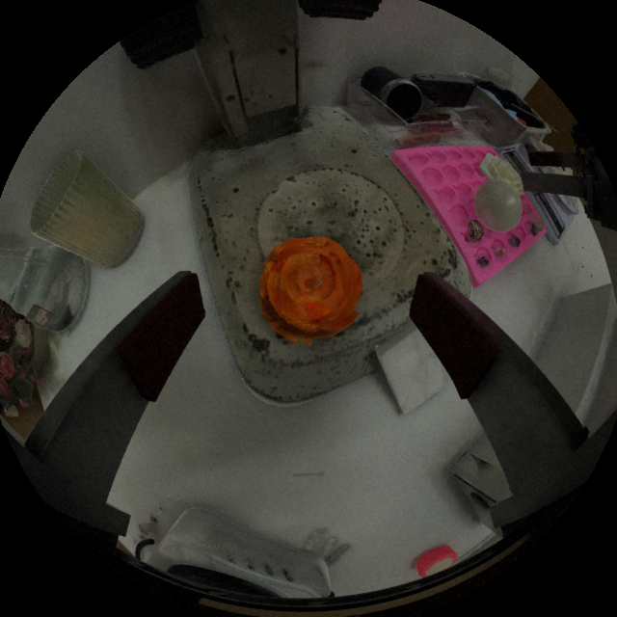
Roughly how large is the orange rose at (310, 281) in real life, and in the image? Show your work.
True size ≈ 5.7 cm
Opposite edges: (310, 237), (310, 346)
Size in pixels = 346 − 237 = 109 px
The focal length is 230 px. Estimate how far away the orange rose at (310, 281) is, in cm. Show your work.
Depth = focal length × true size ÷ size in pixels = 230 × 5.7 ÷ 109 = 12.0 cm
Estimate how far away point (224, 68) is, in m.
0.073
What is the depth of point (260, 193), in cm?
13.8
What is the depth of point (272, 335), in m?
0.124
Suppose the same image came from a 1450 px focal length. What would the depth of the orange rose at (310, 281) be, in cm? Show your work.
Depth = focal length × true size ÷ size in pixels = 1450 × 5.7 ÷ 109 = 75.8 cm
